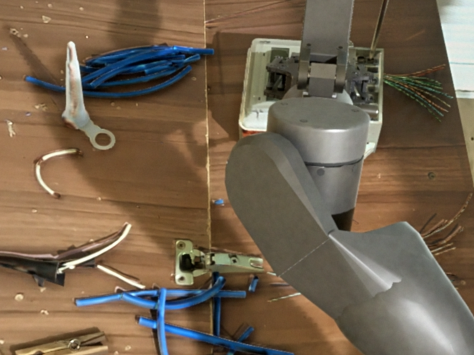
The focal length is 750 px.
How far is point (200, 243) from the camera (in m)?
0.67
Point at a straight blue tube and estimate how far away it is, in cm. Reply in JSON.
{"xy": [236, 344], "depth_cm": 62.6}
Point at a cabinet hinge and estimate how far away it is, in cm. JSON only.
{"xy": [222, 259], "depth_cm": 65.5}
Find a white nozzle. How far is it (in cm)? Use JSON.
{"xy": [74, 90], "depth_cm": 65.0}
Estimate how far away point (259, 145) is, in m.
0.41
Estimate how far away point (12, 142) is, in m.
0.68
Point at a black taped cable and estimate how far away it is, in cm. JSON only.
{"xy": [26, 266], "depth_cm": 61.9}
